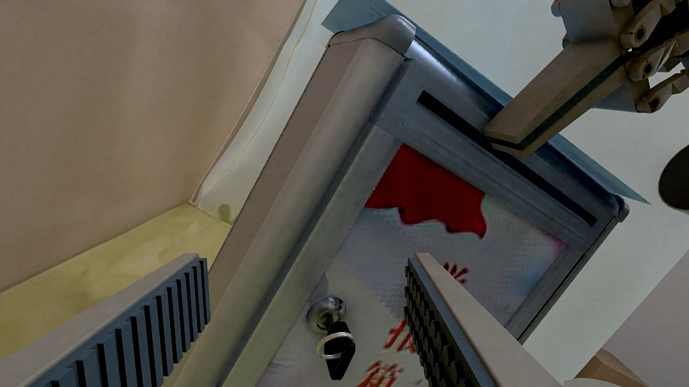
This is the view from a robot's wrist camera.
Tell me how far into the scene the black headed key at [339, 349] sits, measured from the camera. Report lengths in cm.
approx. 14.9cm

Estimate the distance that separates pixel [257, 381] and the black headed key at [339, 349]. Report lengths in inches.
approx. 2.3in

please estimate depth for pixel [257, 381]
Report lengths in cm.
approx. 17.4cm

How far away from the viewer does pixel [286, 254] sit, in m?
approx. 0.155m

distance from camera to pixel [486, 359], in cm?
approx. 4.8cm

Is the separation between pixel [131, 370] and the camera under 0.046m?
no

